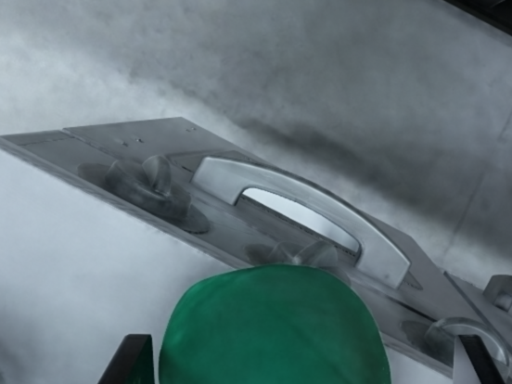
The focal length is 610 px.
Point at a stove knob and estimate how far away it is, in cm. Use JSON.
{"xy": [175, 202], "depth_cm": 24.4}
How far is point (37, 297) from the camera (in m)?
0.207
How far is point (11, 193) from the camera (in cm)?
20.5
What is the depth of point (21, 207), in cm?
20.5
